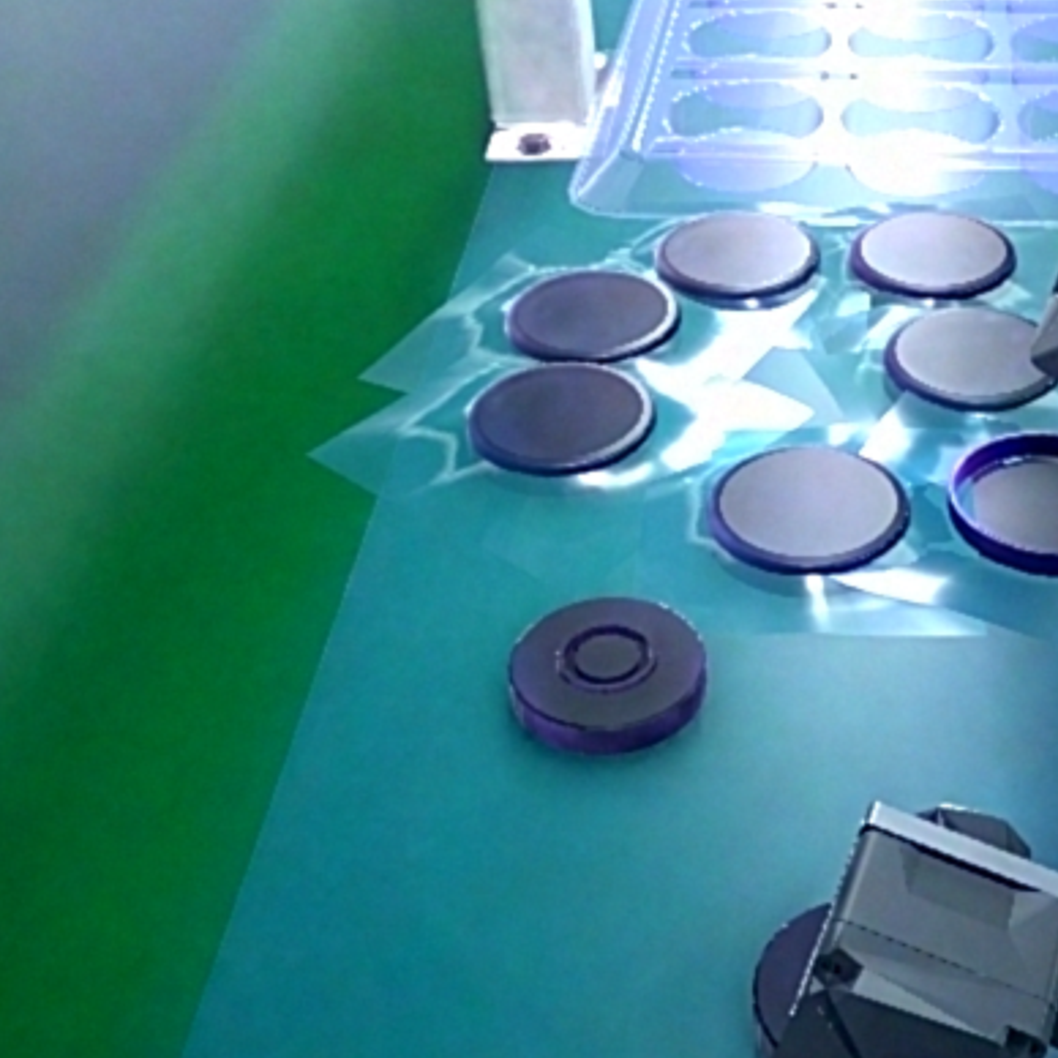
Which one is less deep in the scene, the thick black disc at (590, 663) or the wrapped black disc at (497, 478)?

Measured from the camera, the closer of the thick black disc at (590, 663) and the wrapped black disc at (497, 478) is the thick black disc.

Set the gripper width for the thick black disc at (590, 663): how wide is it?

Measured across, the thick black disc at (590, 663) comes to 0.054 meters.

